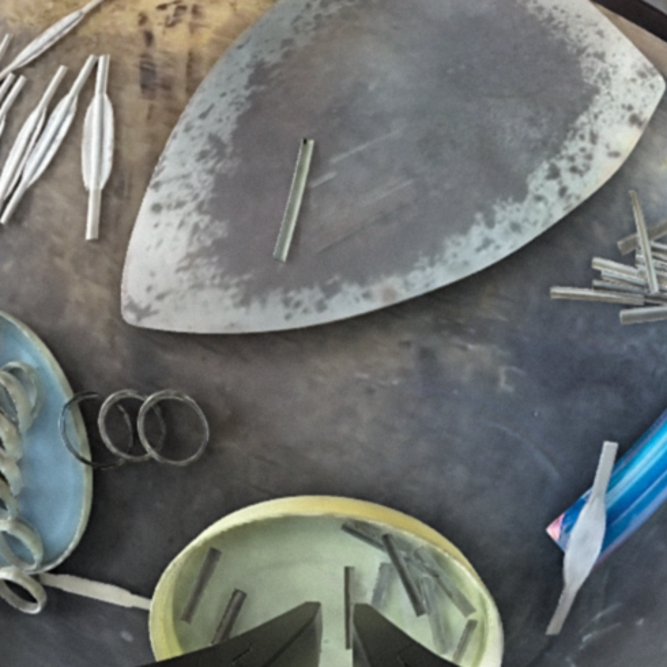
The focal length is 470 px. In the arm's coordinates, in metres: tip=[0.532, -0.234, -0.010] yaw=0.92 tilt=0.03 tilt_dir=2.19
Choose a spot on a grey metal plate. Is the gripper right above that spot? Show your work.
Grey metal plate: pixel (464, 80)
Going straight down, the gripper lands at: (340, 580)
Offset right in the image ≈ 0.037 m
Offset up in the image ≈ 0.150 m
Image right, in the arm's axes = (cos(yaw), sin(yaw)) = (cos(0.92), sin(0.92)) = (0.606, 0.796)
Image up, in the arm's axes = (-sin(yaw), cos(yaw)) = (-0.796, 0.606)
Move = offset right × image right + offset up × image up = 0.037 × (0.606, 0.796) + 0.150 × (-0.796, 0.606) = (-0.097, 0.120) m
Target = tip + move = (0.532, -0.234) + (-0.097, 0.120) = (0.435, -0.114) m
Distance to move = √((-0.097)² + 0.120²) = 0.154 m
Lined up (within 0.02 m)? 0.154 ≥ 0.02, so no
